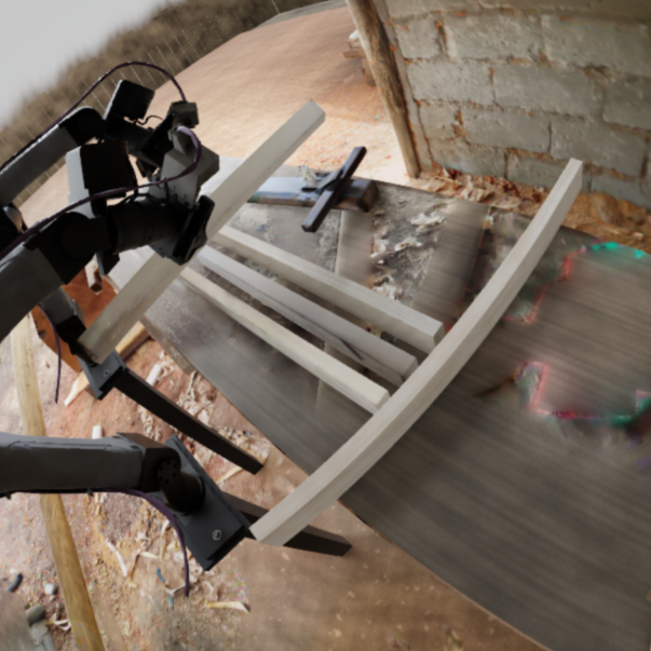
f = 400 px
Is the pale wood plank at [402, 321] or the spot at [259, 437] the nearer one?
the pale wood plank at [402, 321]

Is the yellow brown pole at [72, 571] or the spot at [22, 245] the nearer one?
the spot at [22, 245]

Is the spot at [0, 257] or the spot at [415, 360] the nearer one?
the spot at [0, 257]

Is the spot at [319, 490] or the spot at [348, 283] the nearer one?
the spot at [319, 490]

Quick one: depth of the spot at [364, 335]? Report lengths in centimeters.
54.7 cm

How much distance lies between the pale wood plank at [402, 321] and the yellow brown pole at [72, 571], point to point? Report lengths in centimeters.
139.0 cm

